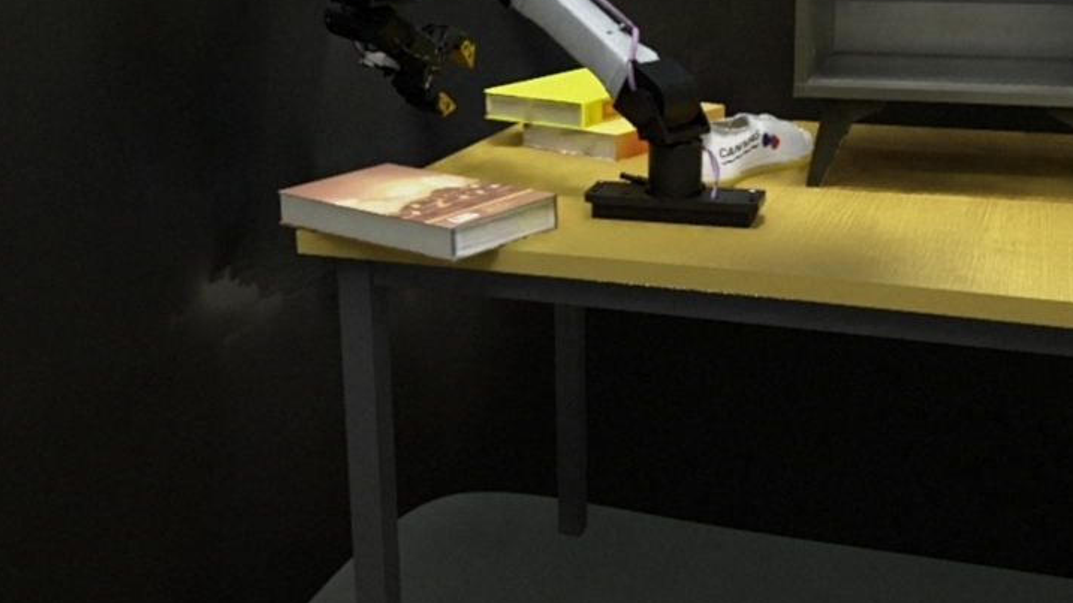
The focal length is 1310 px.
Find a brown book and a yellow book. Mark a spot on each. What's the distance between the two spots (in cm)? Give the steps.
Brown book: at (413, 211), depth: about 137.5 cm
Yellow book: at (572, 99), depth: about 180.8 cm
Offset in the image plane: about 22.0 cm
Depth offset = 180.8 - 137.5 = 43.3 cm
Straight-line distance = sqrt(offset in the image plane^2 + depth offset^2) = sqrt(22.0^2 + 43.3^2) = 48.6 cm
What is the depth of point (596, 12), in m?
1.52
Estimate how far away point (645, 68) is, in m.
1.45
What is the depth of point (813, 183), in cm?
161.4
